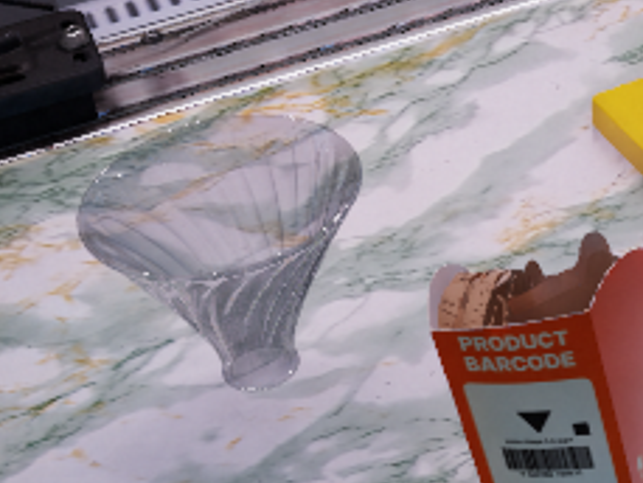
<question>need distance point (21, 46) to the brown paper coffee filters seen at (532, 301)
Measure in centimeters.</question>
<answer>42.5</answer>
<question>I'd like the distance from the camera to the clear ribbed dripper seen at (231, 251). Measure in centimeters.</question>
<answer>92.2</answer>
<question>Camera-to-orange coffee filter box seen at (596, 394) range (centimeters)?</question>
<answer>74.1</answer>
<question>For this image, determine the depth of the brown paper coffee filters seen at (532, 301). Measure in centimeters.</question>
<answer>75.0</answer>
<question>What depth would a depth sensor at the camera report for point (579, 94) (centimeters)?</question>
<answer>105.4</answer>
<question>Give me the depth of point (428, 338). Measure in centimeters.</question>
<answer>92.3</answer>
